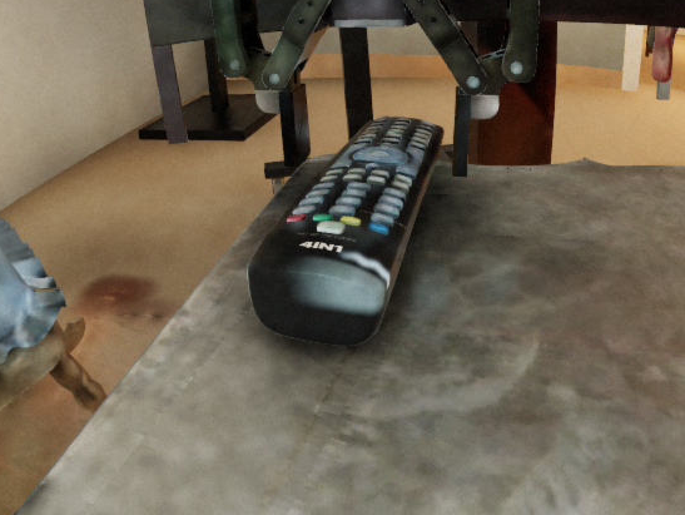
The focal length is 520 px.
**I'm trying to tell which is farther from the camera, pixel (173, 505) or the black tv remote at (314, 277).**
The black tv remote at (314, 277).

**How far from the camera would you say pixel (1, 302) is? In meters, please.**
0.416 meters.

**If I'm looking through this camera, how far away is pixel (524, 436)? In meters, please.**
0.124 meters.

**How far does the camera sit from pixel (124, 189)? In meters, please.**
1.762 meters.

